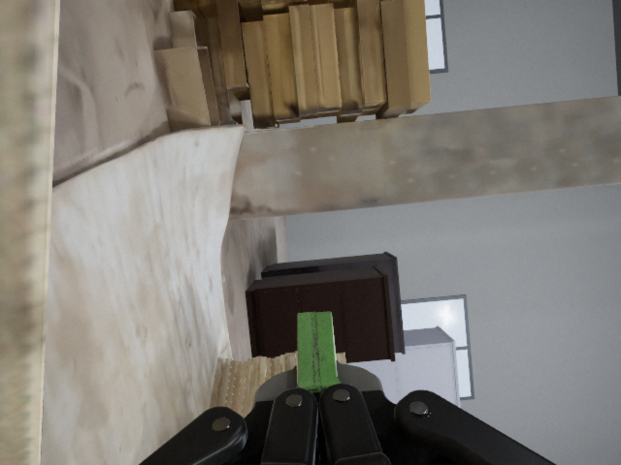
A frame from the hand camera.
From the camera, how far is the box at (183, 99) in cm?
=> Close to 121 centimeters.
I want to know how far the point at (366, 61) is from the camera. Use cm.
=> About 135 centimeters from the camera.
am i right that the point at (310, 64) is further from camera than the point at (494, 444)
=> Yes.
